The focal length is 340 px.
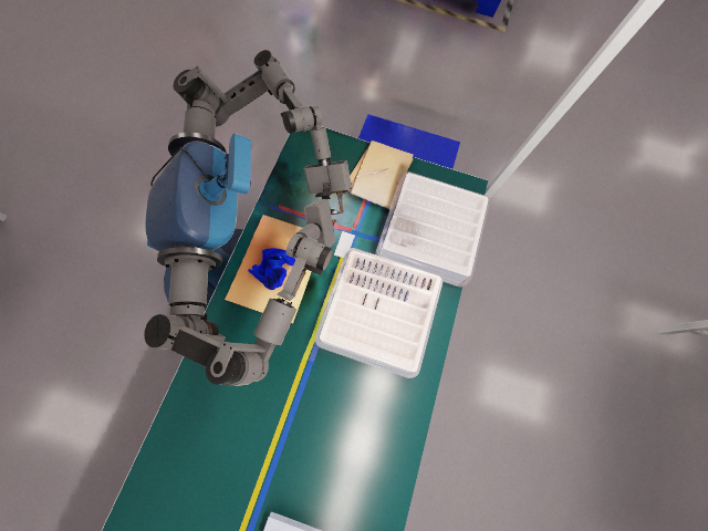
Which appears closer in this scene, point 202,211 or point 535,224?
point 202,211

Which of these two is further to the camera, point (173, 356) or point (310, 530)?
point (173, 356)

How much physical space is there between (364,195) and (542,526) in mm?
1865

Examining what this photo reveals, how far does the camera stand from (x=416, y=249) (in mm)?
1229

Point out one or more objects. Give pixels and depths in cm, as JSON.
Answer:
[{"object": "tan rectangular slab", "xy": [383, 154], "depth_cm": 139.6}, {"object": "blue cloth", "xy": [272, 267], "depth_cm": 119.9}]

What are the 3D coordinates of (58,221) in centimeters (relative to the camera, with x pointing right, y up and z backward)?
(-179.0, 26.4, -207.8)

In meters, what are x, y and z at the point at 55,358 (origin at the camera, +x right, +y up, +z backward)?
(-1.603, -0.503, -1.848)

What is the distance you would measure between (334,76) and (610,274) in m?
2.29

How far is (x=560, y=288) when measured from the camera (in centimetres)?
210.9

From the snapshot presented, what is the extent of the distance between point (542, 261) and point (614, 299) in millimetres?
475

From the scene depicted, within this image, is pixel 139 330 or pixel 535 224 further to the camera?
pixel 535 224

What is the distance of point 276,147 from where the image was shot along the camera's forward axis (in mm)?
2308

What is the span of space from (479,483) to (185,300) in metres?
1.74

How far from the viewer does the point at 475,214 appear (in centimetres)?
125.9

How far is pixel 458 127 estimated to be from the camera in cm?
243.0

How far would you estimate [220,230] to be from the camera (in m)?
0.96

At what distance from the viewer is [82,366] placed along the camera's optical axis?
1.84 m

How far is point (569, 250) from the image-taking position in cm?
218.8
